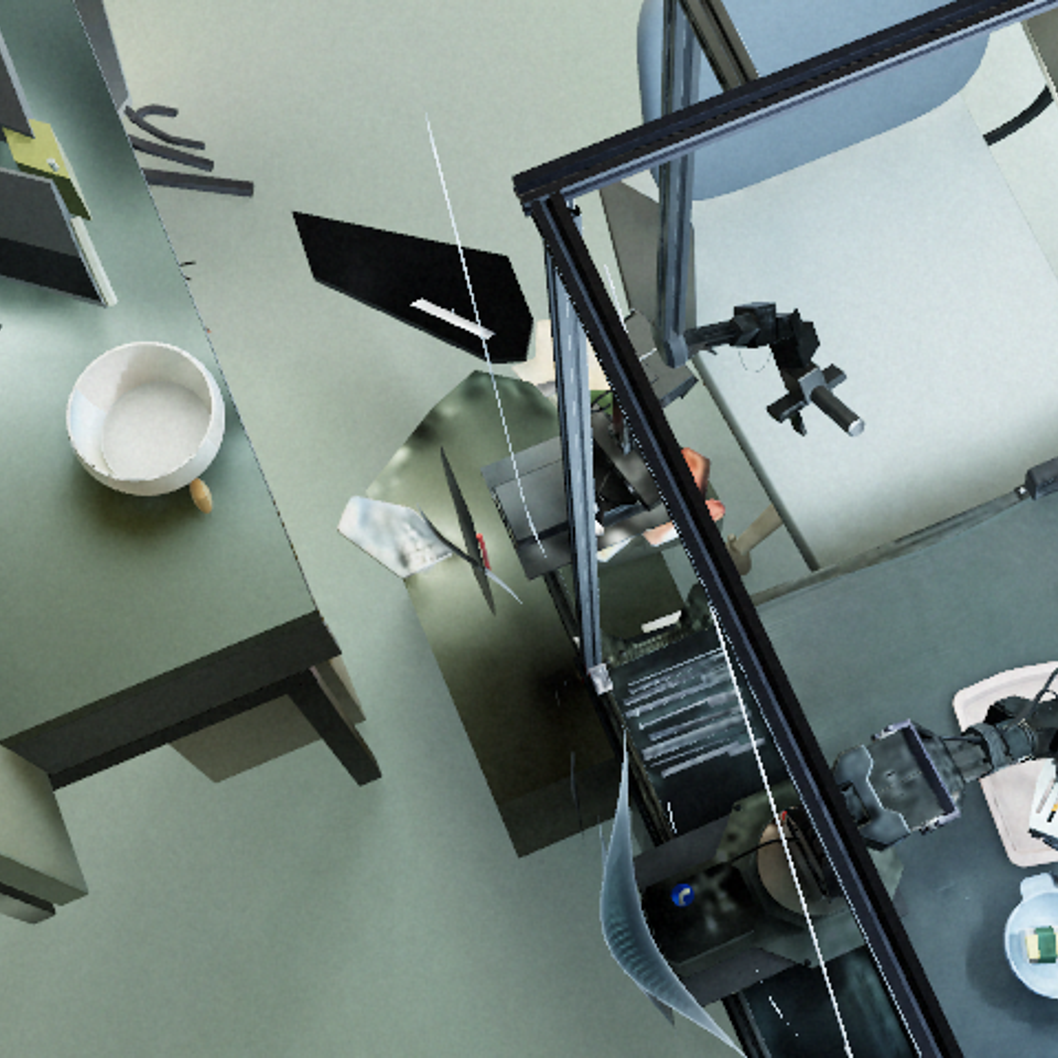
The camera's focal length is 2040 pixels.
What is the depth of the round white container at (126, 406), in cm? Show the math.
True size ≈ 17.8 cm
Edges: (66, 418), (224, 418)
Size in pixels = 224 − 66 = 158 px
Depth = focal length × true size / size in pixels = 2040 × 17.8 / 158 = 229.8 cm
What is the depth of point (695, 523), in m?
1.140
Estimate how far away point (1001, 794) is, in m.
2.377
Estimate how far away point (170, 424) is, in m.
2.294
